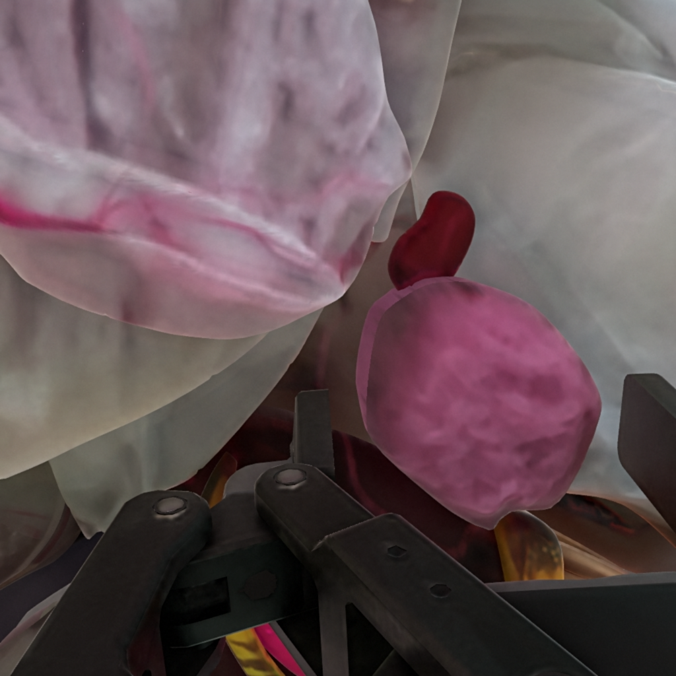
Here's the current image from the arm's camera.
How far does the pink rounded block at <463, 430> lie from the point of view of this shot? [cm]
15.4 centimetres
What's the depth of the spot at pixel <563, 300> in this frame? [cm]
19.6 centimetres
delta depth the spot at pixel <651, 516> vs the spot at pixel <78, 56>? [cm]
8.6 centimetres
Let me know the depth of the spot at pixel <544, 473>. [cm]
14.9 centimetres
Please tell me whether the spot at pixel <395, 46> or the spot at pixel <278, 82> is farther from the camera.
the spot at pixel <395, 46>
